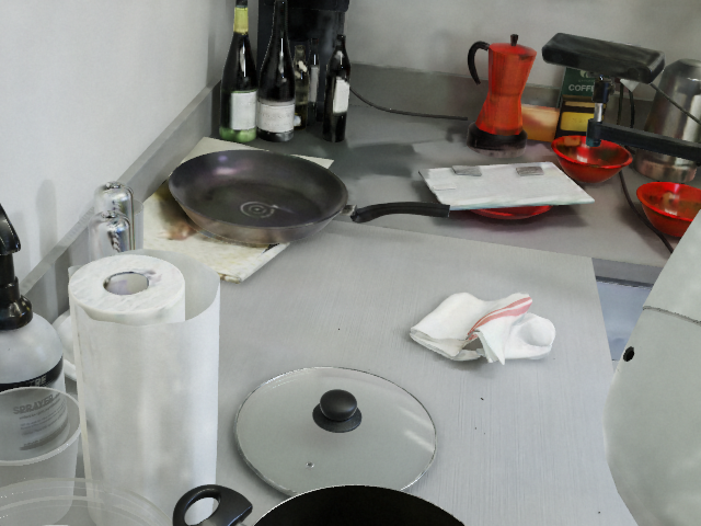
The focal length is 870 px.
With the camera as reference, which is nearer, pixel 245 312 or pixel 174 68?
pixel 245 312

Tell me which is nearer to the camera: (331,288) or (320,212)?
(331,288)

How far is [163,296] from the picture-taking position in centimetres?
79.5

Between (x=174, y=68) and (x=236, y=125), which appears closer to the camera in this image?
(x=174, y=68)

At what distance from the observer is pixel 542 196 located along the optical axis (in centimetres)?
166.7

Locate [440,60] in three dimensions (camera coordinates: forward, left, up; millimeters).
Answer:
(2053, -212, 475)

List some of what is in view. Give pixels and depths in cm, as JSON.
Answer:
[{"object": "white paper towel roll", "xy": [140, 297], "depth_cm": 79.1}, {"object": "striped towel", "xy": [506, 333], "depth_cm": 122.7}, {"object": "glass lid", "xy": [386, 427], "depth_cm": 105.1}, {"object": "frying pan", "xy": [239, 193], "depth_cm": 161.7}, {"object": "flat white board", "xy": [547, 185], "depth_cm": 171.5}]

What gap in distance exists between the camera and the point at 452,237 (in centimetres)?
156.0

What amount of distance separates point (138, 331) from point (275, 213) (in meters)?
0.827

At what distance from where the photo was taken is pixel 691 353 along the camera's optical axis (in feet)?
1.089

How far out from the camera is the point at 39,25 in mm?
1078

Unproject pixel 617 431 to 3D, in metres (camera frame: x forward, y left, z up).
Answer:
(0.353, -0.108, -0.068)

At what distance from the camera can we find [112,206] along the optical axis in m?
1.112

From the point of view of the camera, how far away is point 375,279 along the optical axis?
1406mm

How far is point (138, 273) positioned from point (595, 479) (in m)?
0.594

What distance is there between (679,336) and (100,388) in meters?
0.581

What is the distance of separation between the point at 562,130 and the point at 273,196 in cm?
74.3

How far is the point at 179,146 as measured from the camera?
1661mm
